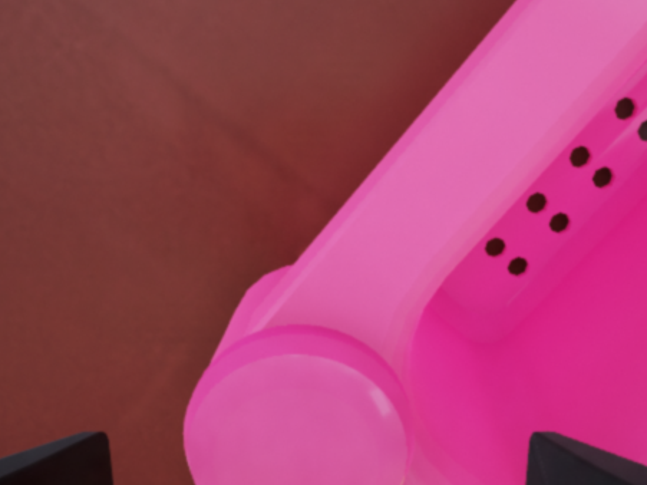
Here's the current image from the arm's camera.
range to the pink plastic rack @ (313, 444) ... 7.1 centimeters
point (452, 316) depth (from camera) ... 13.3 centimeters
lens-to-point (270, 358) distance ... 7.0 centimeters
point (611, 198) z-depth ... 12.7 centimeters
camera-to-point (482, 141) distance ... 6.9 centimeters
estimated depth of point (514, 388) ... 11.7 centimeters
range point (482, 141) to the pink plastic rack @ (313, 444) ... 4.1 centimeters
